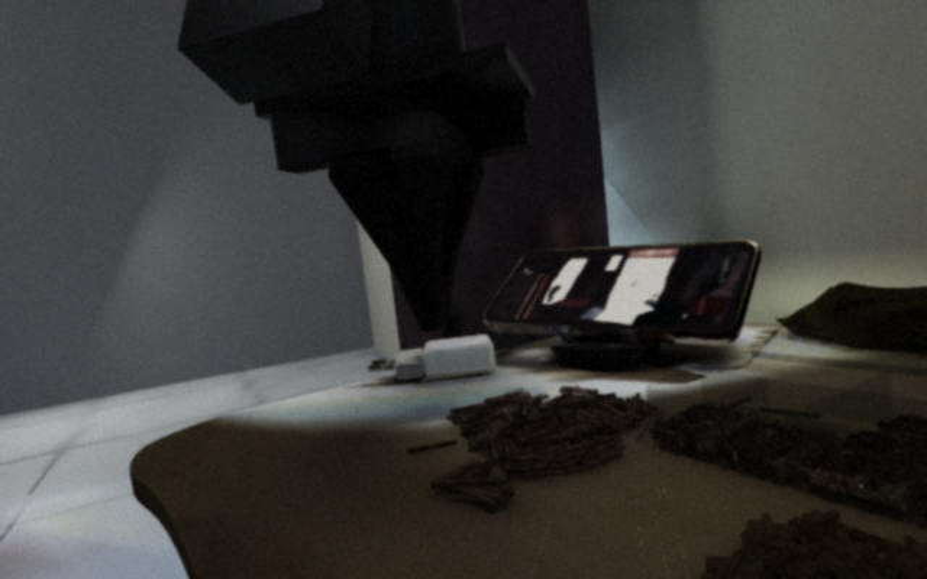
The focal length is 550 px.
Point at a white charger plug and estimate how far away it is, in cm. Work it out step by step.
Position in the image: (458, 358)
Endpoints: (366, 368), (493, 352)
Apparent size = sqrt((493 - 366)^2 + (368 - 352)^2) = 128 px
Real size: about 8.0 cm
Distance from the camera = focal length * real size / apparent size = 550 * 8.0 / 128 = 34.4 cm
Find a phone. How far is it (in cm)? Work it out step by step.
Position in the image: (694, 272)
Endpoints: (497, 293), (751, 293)
Apparent size = 751 - 497 = 254 px
Real size: about 15.7 cm
Distance from the camera = focal length * real size / apparent size = 550 * 15.7 / 254 = 34.0 cm
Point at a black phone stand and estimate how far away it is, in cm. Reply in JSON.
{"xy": [596, 351], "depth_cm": 30.6}
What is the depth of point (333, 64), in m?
0.147
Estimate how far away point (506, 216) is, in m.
0.696
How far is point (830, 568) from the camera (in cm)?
11.3
